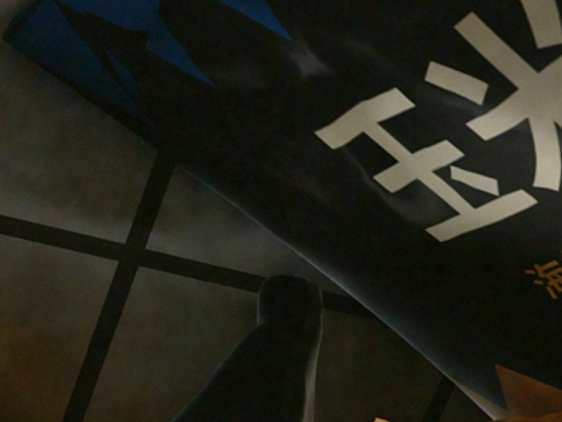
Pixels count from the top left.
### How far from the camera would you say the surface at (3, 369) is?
0.136 meters

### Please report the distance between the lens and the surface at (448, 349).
0.134 meters

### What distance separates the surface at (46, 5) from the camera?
0.120 meters

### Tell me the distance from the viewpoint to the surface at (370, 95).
0.116 meters

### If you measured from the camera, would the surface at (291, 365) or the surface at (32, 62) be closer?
The surface at (291, 365)

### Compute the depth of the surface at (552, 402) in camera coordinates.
0.137 meters

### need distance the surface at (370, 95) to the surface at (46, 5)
0.035 meters

